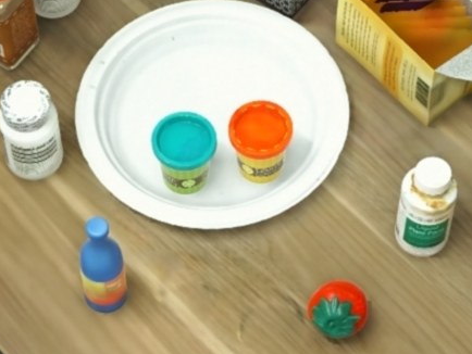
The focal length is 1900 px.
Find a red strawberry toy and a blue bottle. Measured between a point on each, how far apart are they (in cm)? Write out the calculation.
Red strawberry toy: pixel (342, 304), depth ≈ 140.6 cm
Blue bottle: pixel (103, 260), depth ≈ 139.5 cm
Gap in the image plane ≈ 17.9 cm
Depth gap = 140.6 - 139.5 = 1.1 cm
Straight-line distance = √(gap in the image plane² + depth gap²) = √(17.9² + 1.1²) = 17.9 cm
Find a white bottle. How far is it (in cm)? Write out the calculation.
Pixel: (425, 224)
Edge pixels: (398, 208), (452, 218)
Apparent size = √((452 - 398)² + (218 - 208)²) = 55 px
Actual size ≈ 4.1 cm
Distance = focal length × actual size / apparent size = 1900 × 4.1 / 55 = 141.6 cm
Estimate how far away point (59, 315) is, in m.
1.459
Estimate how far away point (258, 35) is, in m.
1.564
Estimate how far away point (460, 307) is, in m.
1.447
